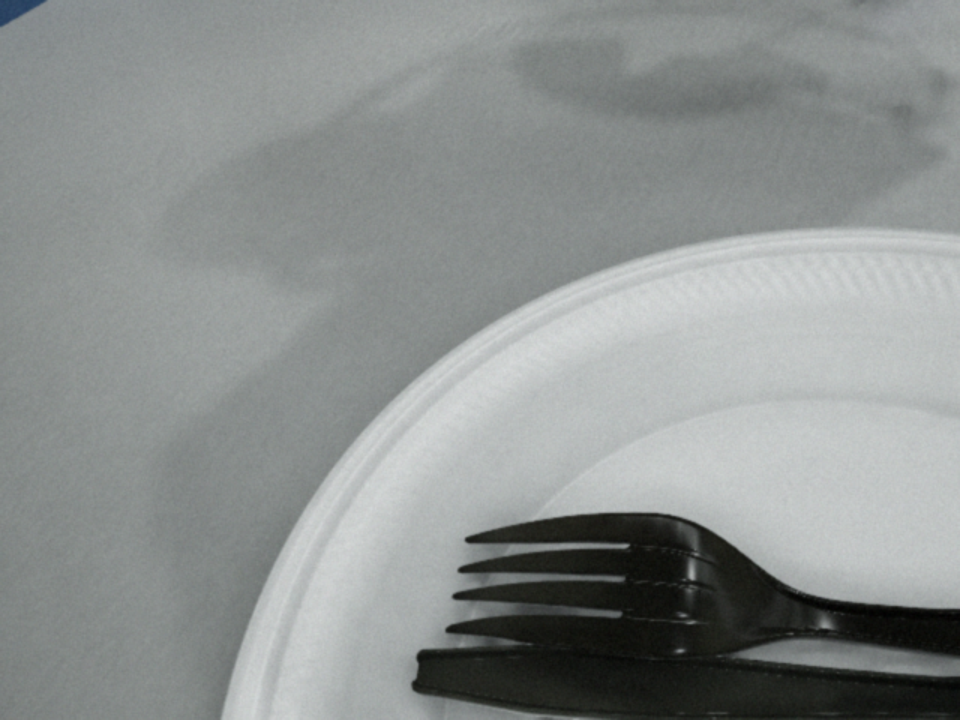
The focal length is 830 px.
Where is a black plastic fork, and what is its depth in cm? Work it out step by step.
Position in the image: (687, 602)
Edges: (702, 526), (702, 658)
Apparent size = 658 - 526 = 132 px
True size ≈ 2.4 cm
Distance from the camera = focal length * true size / apparent size = 830 * 2.4 / 132 = 15.1 cm
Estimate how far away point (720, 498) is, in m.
0.19
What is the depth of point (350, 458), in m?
0.18
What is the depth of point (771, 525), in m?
0.18
